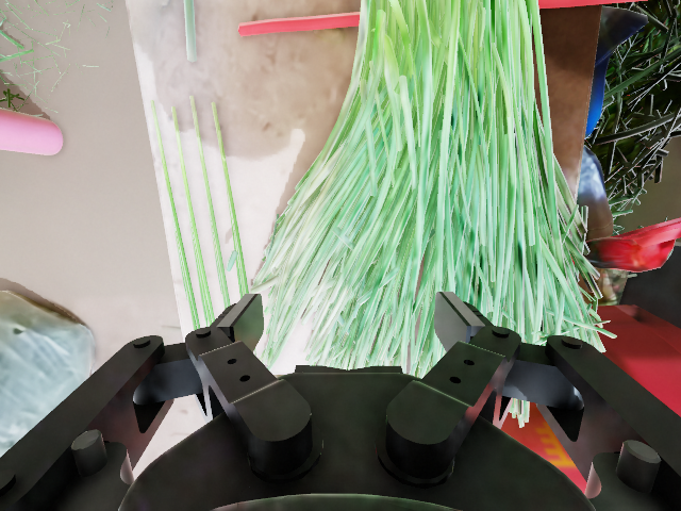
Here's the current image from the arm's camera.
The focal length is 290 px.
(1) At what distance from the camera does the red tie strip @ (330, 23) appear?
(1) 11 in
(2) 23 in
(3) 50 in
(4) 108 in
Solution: 1
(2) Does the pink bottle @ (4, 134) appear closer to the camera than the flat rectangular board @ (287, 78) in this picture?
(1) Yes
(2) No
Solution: 2
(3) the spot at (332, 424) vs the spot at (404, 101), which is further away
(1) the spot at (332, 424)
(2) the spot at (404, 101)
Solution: 2
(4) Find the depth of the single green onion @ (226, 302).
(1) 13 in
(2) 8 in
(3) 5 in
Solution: 1
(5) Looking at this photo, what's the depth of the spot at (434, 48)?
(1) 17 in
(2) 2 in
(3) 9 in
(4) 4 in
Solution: 3
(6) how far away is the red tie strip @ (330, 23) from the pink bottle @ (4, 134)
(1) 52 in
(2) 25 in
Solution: 2
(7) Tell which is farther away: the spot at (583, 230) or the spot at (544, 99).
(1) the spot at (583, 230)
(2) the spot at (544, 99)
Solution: 1
